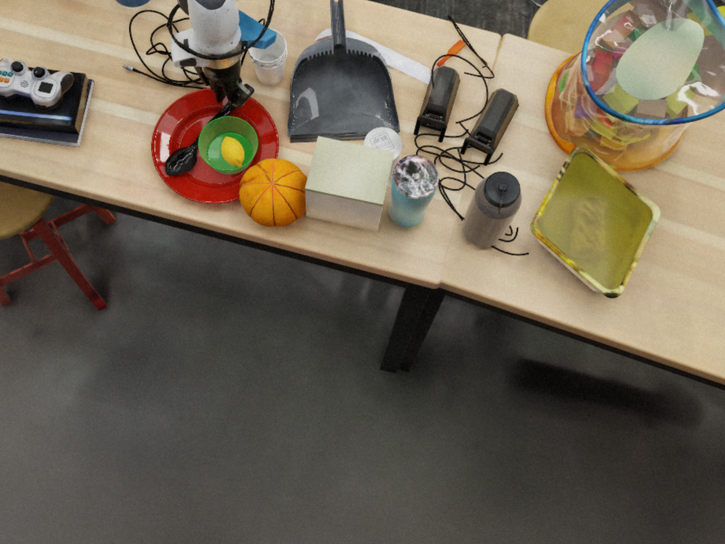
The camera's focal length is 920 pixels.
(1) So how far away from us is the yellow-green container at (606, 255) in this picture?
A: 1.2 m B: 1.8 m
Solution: B
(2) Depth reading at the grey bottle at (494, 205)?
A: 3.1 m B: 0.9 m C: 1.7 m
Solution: C
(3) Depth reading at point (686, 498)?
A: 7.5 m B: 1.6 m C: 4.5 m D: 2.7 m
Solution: D
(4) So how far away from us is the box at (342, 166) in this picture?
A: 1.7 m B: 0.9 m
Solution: A
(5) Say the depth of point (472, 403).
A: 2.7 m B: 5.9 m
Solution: A
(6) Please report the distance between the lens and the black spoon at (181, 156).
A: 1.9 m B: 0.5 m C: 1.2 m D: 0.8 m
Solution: A
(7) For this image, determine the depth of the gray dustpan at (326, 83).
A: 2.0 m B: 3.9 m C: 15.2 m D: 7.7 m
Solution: A
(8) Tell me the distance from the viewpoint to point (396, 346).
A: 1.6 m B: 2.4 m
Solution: B
